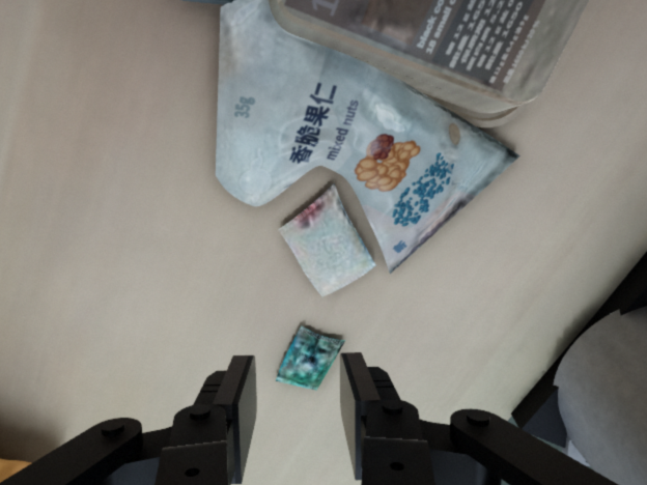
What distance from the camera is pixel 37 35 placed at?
0.27 meters

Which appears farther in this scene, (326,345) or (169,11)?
(326,345)

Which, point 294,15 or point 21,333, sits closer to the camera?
point 294,15

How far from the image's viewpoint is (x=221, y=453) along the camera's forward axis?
0.09 m

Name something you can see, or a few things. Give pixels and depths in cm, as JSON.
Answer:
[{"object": "small white packet", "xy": [331, 270], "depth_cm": 33.0}, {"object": "small green rectangle", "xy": [308, 359], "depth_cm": 36.0}]

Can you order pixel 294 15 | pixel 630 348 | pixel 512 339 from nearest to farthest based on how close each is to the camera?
pixel 294 15 → pixel 630 348 → pixel 512 339

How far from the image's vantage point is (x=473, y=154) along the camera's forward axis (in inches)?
11.87

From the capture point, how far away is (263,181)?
0.29 metres

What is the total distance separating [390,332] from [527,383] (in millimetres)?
128

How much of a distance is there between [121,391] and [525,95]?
1.167 ft

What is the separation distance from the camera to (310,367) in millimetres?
362

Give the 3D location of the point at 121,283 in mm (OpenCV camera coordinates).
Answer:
(-147, 30, 340)

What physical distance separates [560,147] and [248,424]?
10.99 inches

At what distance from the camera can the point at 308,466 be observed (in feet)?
1.38

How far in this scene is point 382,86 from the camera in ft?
0.88

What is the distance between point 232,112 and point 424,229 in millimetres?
147

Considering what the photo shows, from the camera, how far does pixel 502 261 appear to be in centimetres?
34.8

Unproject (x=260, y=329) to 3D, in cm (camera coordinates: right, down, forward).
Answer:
(-4.8, 6.7, 36.1)
